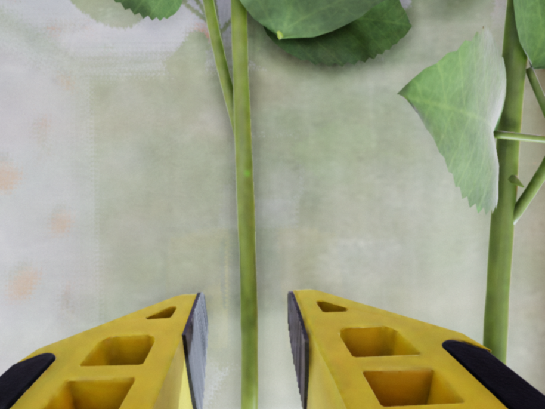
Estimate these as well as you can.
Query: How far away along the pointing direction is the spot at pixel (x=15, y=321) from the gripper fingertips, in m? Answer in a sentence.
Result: The remaining forward travel before the fingers are even with the spot at pixel (x=15, y=321) is 0.018 m.
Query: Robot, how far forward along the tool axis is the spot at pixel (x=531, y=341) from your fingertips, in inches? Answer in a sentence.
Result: The gripper's remaining advance to be level with the spot at pixel (x=531, y=341) is 0.5 in.
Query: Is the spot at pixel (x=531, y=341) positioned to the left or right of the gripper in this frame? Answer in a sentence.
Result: The side of the gripper that the spot at pixel (x=531, y=341) is on is the right.
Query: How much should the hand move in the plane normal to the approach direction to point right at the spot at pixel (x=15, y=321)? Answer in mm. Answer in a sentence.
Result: In the tool frame, pointing the fingers straight at the spot at pixel (x=15, y=321) calls for a shift of 74 mm to the left and 23 mm down.
